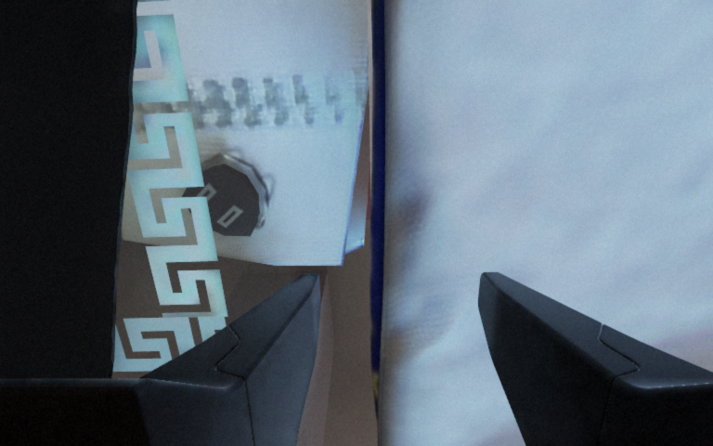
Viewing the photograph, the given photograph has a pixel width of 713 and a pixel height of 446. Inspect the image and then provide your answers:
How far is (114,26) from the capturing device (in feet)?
0.504

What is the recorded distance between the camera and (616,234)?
13.1 centimetres

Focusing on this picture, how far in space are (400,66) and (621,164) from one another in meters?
0.070

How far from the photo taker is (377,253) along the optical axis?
0.158 meters

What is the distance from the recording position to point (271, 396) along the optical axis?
0.071 metres

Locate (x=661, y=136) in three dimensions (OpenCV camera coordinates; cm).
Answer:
(8.6, -2.4, 12.0)

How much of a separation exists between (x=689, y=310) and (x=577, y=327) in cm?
9.9

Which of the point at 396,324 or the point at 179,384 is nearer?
the point at 179,384

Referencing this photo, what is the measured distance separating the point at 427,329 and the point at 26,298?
0.609 feet

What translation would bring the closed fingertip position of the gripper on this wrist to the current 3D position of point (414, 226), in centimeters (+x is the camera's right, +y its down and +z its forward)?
(0.7, -1.7, 2.1)

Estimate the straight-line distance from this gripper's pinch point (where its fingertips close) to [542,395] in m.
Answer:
0.043

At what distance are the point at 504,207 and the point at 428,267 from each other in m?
0.030

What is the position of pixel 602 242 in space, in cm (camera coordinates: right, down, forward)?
(7.6, 0.6, 13.2)

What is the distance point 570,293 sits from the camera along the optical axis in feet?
0.455

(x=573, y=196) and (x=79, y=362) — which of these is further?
(x=79, y=362)

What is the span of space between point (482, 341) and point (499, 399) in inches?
1.05

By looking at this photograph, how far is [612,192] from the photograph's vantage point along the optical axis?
0.126m

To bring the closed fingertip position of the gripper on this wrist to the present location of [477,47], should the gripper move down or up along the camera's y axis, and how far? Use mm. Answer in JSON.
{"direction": "up", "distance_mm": 64}

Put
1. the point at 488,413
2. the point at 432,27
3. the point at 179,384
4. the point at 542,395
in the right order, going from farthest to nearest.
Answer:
the point at 488,413 > the point at 432,27 > the point at 542,395 > the point at 179,384

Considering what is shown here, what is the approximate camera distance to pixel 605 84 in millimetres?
115

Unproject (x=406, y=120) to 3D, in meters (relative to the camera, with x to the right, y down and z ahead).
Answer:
(0.014, -0.029, 0.122)

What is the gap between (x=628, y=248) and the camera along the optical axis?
0.435 ft

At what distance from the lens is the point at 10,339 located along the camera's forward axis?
8.16 inches

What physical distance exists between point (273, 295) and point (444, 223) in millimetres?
62

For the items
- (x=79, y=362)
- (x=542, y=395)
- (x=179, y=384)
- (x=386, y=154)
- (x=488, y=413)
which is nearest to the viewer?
(x=179, y=384)

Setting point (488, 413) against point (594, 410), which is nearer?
point (594, 410)

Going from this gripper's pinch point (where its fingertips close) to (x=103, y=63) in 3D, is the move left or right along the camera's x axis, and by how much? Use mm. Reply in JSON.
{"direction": "left", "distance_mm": 105}
